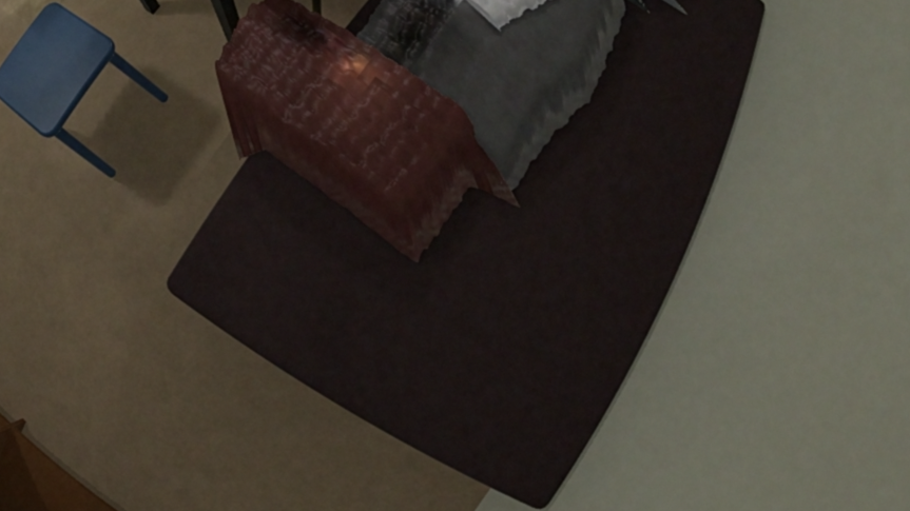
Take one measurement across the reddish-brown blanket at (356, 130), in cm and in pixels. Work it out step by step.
Physical size ≈ 65.7 cm
Edges: (221, 52), (463, 193)
Size in the image = sqrt((463 - 221)^2 + (193 - 52)^2) = 280 px
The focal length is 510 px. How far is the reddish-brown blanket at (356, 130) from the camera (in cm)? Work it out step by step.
Depth = focal length * physical size / size in the image = 510 * 65.7 / 280 = 119.7 cm
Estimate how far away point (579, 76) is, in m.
1.24
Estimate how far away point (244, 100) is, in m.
1.08
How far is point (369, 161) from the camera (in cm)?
107.7
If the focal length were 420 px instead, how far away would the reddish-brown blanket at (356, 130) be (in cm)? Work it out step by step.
Depth = focal length * physical size / size in the image = 420 * 65.7 / 280 = 98.5 cm
